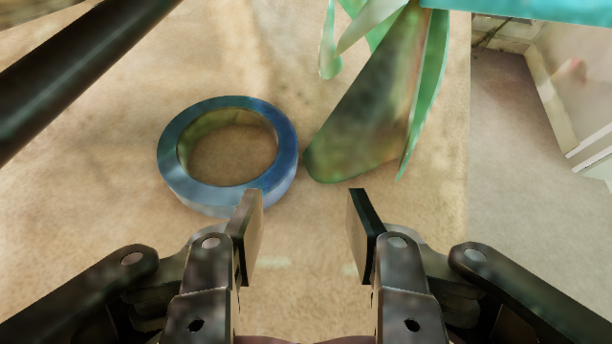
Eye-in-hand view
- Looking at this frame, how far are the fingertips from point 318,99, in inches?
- roughly 6.8 inches
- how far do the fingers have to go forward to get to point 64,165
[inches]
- 3.7 inches forward.
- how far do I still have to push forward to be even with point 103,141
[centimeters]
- 11.5 centimeters more.
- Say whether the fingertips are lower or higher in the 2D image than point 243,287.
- The fingertips are higher in the 2D image.
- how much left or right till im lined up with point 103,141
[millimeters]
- Close to 176 millimeters to the left.
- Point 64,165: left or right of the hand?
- Left.
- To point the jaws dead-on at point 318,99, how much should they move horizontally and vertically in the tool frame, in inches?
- Shift 0.5 inches to the right and 1.1 inches up.
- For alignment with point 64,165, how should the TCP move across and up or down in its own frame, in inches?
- To center point 64,165 on the tool axis, the gripper moves 7.8 inches to the left and 0.6 inches down.
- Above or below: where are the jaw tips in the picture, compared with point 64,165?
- The jaw tips appear below point 64,165 in the picture.
